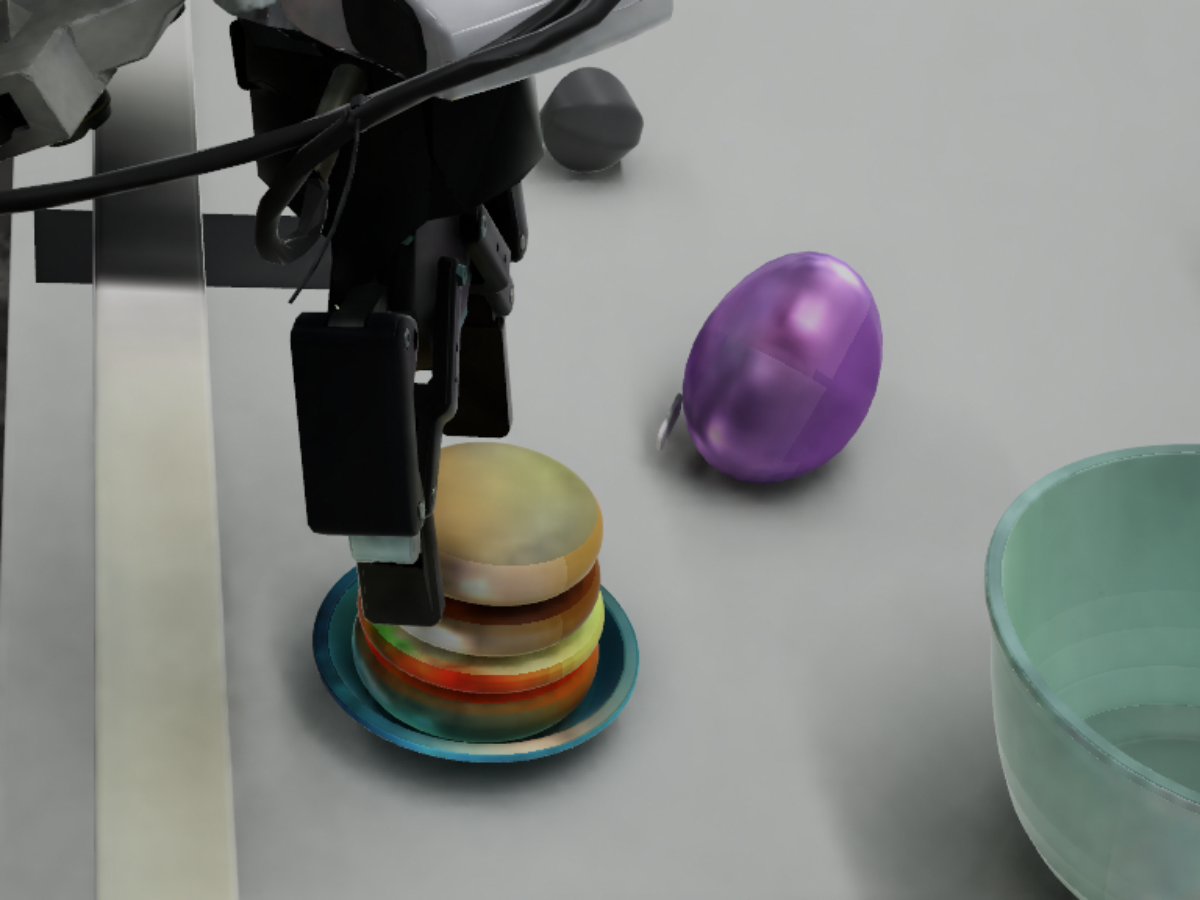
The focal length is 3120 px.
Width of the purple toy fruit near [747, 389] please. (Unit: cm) 5.9
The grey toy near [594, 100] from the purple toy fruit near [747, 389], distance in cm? 19.3
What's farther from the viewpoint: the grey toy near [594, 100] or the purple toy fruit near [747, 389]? grey toy
